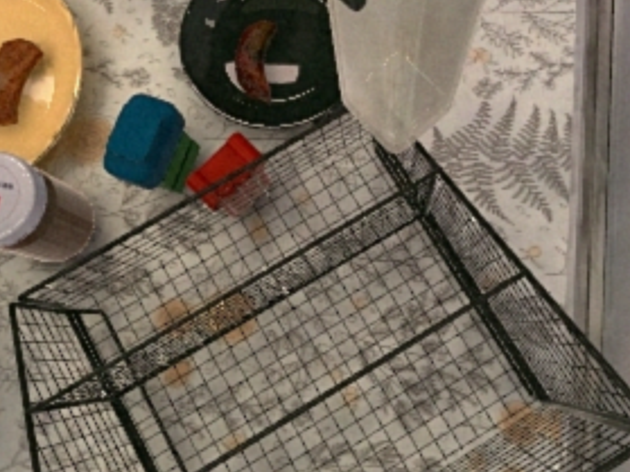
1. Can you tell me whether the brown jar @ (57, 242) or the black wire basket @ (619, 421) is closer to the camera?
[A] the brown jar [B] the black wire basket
B
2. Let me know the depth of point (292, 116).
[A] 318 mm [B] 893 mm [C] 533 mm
C
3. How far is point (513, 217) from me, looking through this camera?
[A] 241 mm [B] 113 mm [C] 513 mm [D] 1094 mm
C
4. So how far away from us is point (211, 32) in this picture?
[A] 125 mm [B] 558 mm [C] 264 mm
B
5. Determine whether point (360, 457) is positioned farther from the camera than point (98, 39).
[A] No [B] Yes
A
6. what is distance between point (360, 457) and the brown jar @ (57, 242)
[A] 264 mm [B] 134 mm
A
